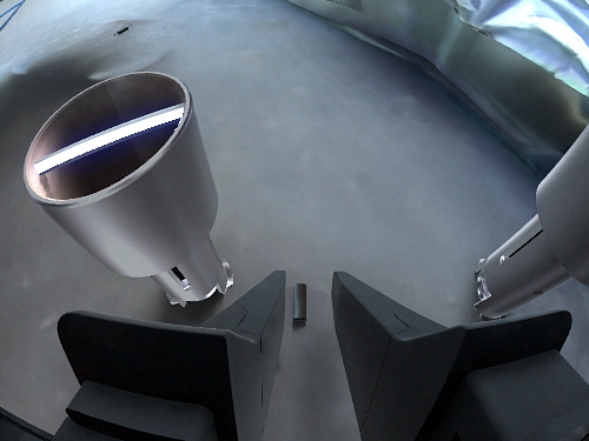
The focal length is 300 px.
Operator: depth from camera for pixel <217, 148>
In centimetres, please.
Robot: 16.7 cm from the camera.
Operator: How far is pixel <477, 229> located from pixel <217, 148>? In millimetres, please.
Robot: Somewhere around 153 mm.
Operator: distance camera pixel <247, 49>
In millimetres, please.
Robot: Roughly 233 mm.
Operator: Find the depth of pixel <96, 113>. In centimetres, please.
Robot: Its depth is about 6.0 cm.
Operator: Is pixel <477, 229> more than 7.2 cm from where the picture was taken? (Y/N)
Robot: Y
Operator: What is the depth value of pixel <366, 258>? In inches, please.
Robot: Roughly 5.2 in from the viewpoint.
